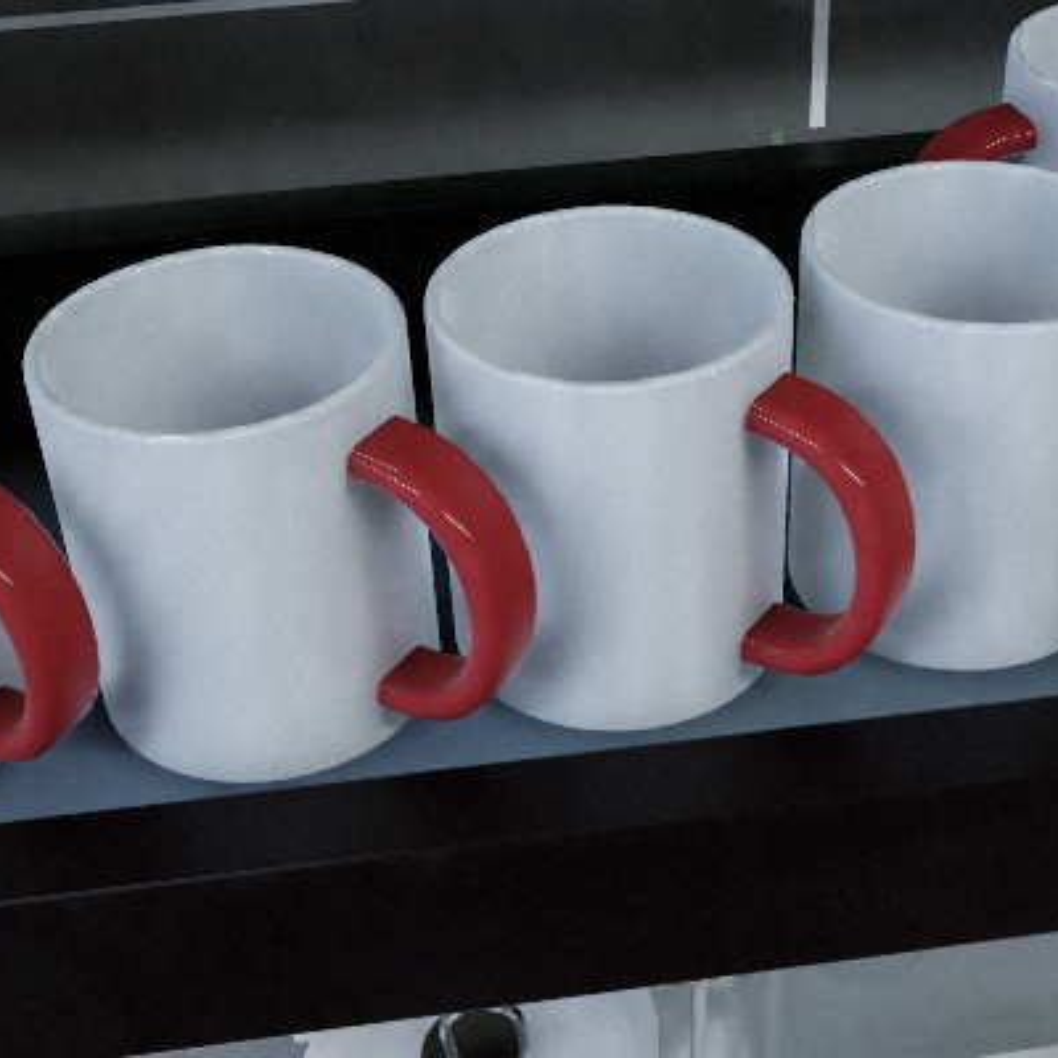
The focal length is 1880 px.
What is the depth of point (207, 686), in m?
0.41
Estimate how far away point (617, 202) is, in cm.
66.0
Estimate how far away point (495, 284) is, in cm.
44.6
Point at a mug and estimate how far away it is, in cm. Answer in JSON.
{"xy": [612, 480], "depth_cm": 39.8}
